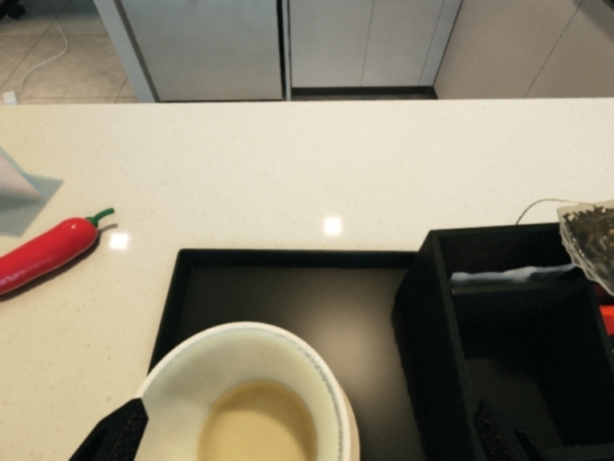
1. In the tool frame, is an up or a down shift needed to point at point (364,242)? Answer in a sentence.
In the tool frame, the vertical direction toward point (364,242) is down.
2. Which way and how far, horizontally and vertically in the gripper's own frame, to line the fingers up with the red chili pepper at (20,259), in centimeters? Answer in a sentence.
The in-plane displacement from the gripper axis to the red chili pepper at (20,259) amounts to 21.8 cm left and 5.0 cm down.
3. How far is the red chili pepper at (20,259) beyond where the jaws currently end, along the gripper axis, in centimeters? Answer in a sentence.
To be level with the red chili pepper, the gripper must still advance 15.2 cm.
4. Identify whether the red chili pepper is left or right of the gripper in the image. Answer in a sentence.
Relative to the gripper, the red chili pepper is on the left.
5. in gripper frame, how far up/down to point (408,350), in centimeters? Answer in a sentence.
The TCP, moving up or down in the gripper's own frame to center on point (408,350), needs to go 9.8 cm down.
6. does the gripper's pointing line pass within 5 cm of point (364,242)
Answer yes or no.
no
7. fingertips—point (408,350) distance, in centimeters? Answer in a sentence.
Distance from the claw tips to point (408,350) is estimated at 16.2 cm.
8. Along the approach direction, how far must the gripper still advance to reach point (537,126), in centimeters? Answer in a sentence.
Depth-wise, along the approach, point (537,126) lies in front of the fingers by 33.5 cm.
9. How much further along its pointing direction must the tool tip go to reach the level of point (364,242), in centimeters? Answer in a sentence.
The forward offset of point (364,242) from the gripper's fingertips along the approach axis is 19.4 cm.
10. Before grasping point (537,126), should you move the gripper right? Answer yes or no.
yes
